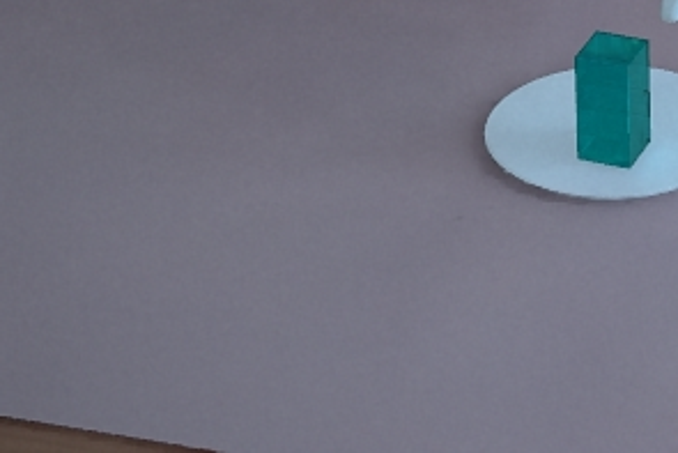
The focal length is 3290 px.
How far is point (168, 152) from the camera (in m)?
1.140
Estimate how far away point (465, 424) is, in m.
0.999
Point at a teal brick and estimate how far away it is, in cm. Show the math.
Location: (621, 63)
Edges: (612, 34), (612, 165)
Apparent size = 165 - 34 = 131 px
True size: about 4.5 cm
Depth = focal length * true size / apparent size = 3290 * 4.5 / 131 = 113.0 cm
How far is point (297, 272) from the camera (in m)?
1.073
